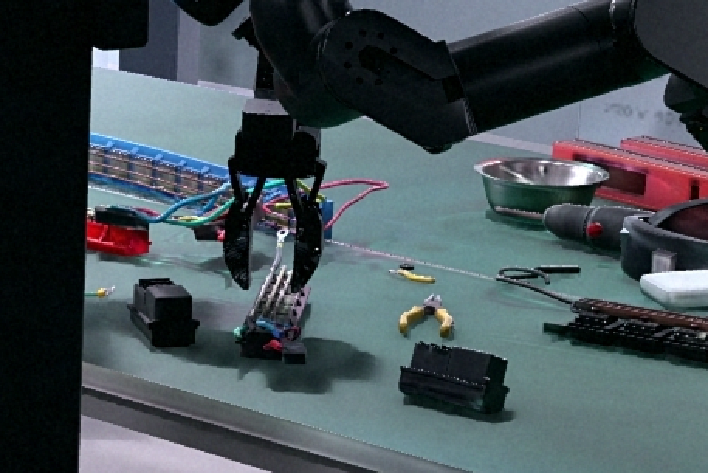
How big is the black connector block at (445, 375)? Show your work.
Actual size ≈ 10.2 cm
Edge pixels: (399, 366), (509, 388)
Size in the image = √((509 − 399)² + (388 − 366)²) = 112 px
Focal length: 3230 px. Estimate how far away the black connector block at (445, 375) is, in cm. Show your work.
Distance = focal length × actual size / size in the image = 3230 × 10.2 / 112 = 294.2 cm
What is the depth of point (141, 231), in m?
3.54
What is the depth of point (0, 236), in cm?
271.4
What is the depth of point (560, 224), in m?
3.62
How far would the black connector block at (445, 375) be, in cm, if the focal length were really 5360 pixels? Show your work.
Distance = focal length × actual size / size in the image = 5360 × 10.2 / 112 = 488.1 cm
